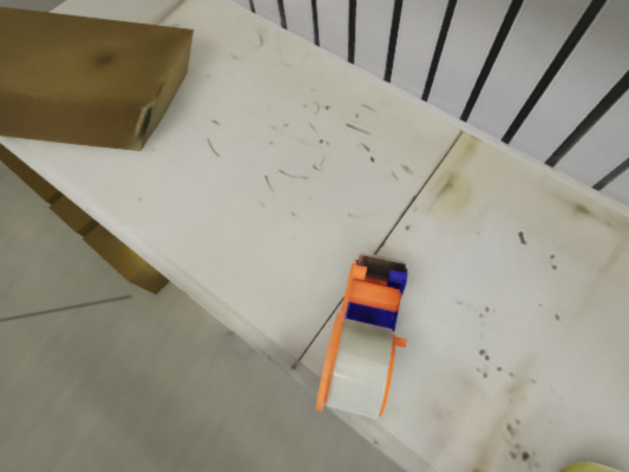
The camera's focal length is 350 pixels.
I'd like the distance from the camera to the white tape roll near (354, 356). (Unit: inches) Digits only.
Answer:
11.5
I'd like the distance from the camera to the brown carton near (120, 61). (Unit: inches) Digits only.
Answer:
19.9
I'd like the distance from the camera to point (272, 18). (Unit: inches) Digits only.
Answer:
24.5
